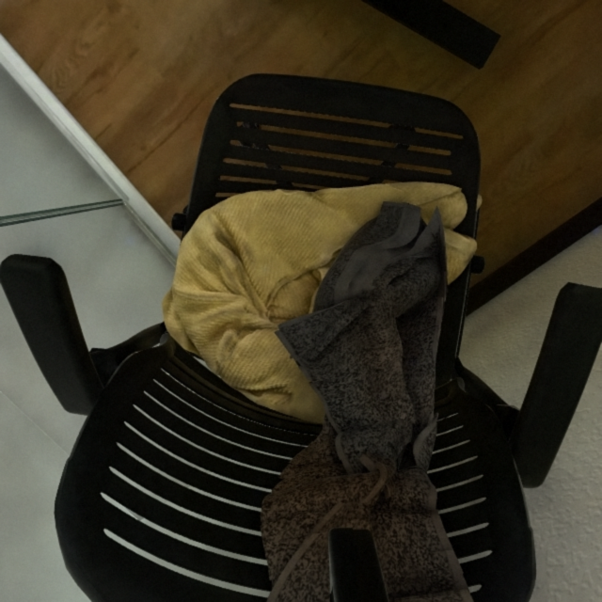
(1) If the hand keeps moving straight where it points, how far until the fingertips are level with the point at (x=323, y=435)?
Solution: 37.6 centimeters
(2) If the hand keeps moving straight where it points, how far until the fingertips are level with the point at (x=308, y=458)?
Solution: 35.8 centimeters
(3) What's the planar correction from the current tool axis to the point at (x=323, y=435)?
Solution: right 1.2 centimeters and down 13.7 centimeters
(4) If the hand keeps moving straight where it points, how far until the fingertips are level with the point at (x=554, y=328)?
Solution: 33.5 centimeters
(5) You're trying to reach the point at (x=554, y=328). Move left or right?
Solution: right
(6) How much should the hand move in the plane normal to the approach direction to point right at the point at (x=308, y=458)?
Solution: left 0.4 centimeters and down 15.7 centimeters
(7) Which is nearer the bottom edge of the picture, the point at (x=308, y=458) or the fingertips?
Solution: the fingertips
